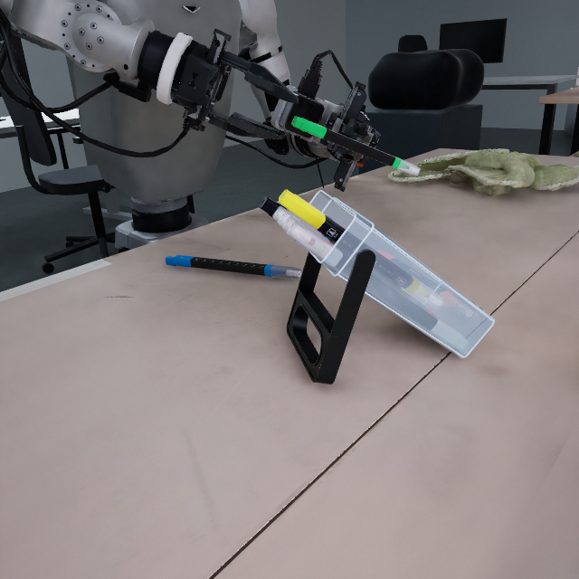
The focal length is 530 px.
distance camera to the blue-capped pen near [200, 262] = 54.5 centimetres.
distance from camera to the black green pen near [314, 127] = 50.0 centimetres.
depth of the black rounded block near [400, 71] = 213.3 centimetres.
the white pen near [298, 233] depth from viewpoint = 30.4 centimetres.
